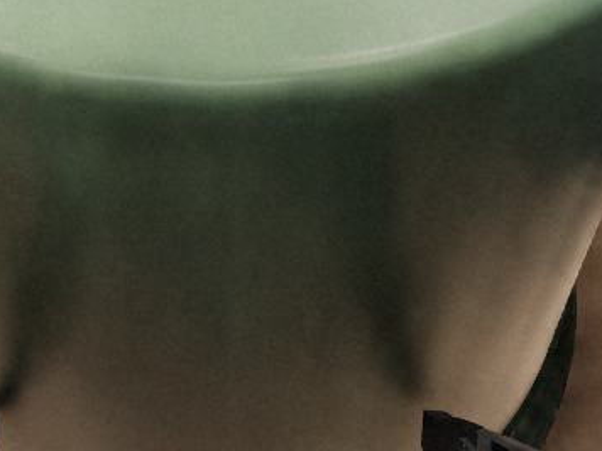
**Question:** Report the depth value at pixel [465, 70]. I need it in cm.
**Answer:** 12.1 centimeters

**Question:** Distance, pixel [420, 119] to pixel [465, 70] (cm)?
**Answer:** 0.8 centimeters

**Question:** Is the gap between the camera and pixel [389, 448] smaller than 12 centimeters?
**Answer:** nope

